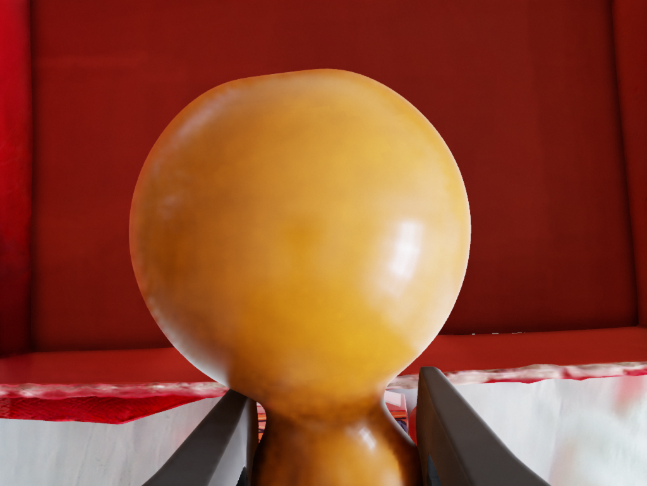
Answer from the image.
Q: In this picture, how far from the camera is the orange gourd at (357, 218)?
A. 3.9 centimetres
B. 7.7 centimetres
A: B
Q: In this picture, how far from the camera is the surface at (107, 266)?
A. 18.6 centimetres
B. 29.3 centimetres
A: B
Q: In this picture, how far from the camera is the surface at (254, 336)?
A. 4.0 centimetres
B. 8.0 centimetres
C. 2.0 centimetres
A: B
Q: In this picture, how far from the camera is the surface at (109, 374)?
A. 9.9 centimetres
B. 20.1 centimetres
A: B
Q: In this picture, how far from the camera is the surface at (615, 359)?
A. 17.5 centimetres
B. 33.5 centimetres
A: A
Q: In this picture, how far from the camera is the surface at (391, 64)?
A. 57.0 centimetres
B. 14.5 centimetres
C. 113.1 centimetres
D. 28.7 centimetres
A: D
